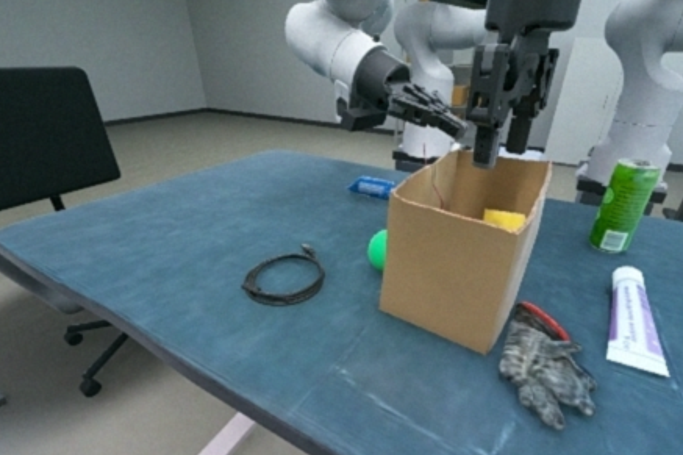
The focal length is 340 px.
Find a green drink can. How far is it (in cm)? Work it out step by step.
Position in the image: (624, 197)
Opposite edges: (605, 251), (641, 159)
Apparent size = √((641 − 605)² + (251 − 159)²) = 99 px
Real size ≈ 14.9 cm
Distance = focal length × real size / apparent size = 340 × 14.9 / 99 = 51.2 cm
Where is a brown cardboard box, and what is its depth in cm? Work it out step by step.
Position in the image: (432, 283)
Opposite edges: (387, 226), (527, 260)
Apparent size = √((527 − 387)² + (260 − 226)²) = 144 px
Real size ≈ 15.8 cm
Distance = focal length × real size / apparent size = 340 × 15.8 / 144 = 37.3 cm
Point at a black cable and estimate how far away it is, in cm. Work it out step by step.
Position in the image: (291, 296)
Opposite edges: (248, 297), (321, 264)
Apparent size = √((321 − 248)² + (297 − 264)²) = 80 px
Real size ≈ 10.6 cm
Distance = focal length × real size / apparent size = 340 × 10.6 / 80 = 45.0 cm
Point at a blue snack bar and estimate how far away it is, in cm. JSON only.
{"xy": [375, 185], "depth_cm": 72.4}
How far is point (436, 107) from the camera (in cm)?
47.3
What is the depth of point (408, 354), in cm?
36.0
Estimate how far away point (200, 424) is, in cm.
105.6
